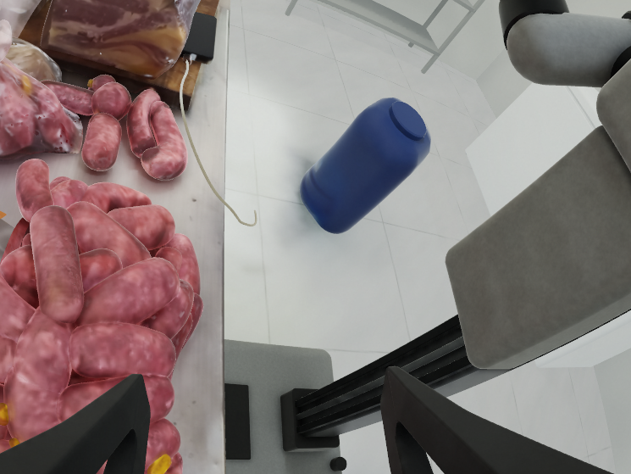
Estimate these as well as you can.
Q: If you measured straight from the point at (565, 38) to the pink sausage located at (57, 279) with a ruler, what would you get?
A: 20.6 in.
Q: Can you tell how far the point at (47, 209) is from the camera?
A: 13.1 in.
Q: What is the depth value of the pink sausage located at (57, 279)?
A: 12.1 in.
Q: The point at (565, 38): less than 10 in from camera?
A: No.
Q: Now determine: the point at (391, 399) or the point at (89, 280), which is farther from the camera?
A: The point at (89, 280).
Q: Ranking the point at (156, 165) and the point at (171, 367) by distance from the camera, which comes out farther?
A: The point at (156, 165).
